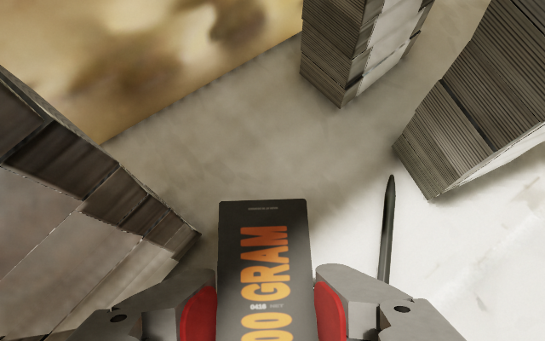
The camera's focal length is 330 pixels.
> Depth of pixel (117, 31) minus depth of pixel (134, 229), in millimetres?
46 mm, approximately.
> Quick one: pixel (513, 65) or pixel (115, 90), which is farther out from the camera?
Pixel (115, 90) is the more distant one.
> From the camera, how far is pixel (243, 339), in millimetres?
I'd estimate 159 mm.
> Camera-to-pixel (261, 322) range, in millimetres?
It's roughly 162 mm from the lens.
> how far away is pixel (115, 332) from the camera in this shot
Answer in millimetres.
114 mm or so.
